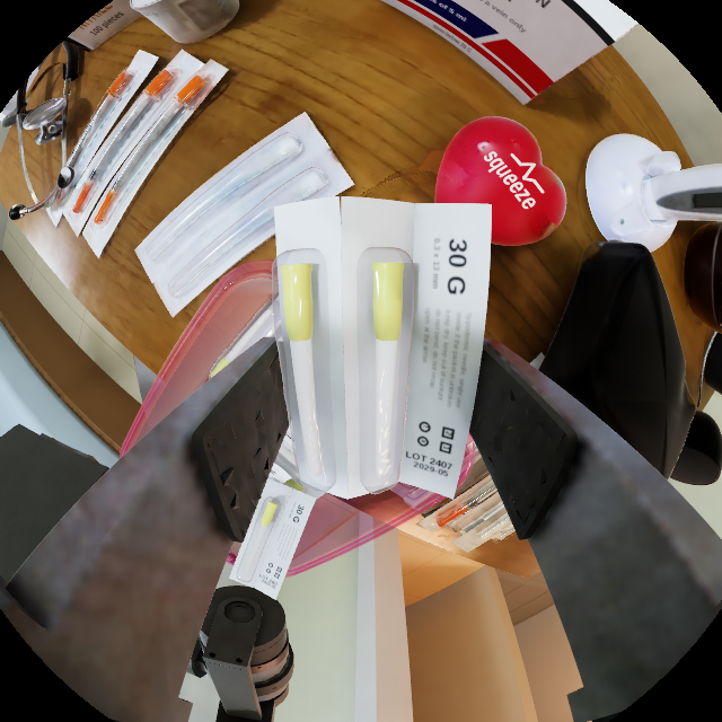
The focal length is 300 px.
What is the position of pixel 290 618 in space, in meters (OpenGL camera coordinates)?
(-0.387, -1.413, -1.197)

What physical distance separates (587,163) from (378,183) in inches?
5.82

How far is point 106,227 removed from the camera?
0.483 feet

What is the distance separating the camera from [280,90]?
0.123 m

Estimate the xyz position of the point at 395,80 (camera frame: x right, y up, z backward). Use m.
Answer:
(0.020, 0.163, -0.121)

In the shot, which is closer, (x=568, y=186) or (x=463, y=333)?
(x=463, y=333)

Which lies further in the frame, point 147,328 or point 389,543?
point 389,543

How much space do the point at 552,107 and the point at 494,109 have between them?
0.047 m

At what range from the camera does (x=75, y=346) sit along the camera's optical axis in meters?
1.104

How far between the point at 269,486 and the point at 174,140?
0.242 m

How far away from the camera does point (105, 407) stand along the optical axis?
1.055m

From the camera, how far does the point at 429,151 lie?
138 millimetres

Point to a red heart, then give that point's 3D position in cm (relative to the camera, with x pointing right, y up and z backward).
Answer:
(494, 167), at (5.7, 8.3, -10.2)

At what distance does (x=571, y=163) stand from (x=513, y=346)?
0.134m

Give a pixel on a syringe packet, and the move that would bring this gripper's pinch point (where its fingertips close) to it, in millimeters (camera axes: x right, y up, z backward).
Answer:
(186, 94), offset (-109, 165, -28)

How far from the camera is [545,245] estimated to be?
155 mm

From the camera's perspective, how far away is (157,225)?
152 millimetres

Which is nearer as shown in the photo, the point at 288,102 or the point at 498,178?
the point at 498,178

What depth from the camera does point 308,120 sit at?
129 millimetres
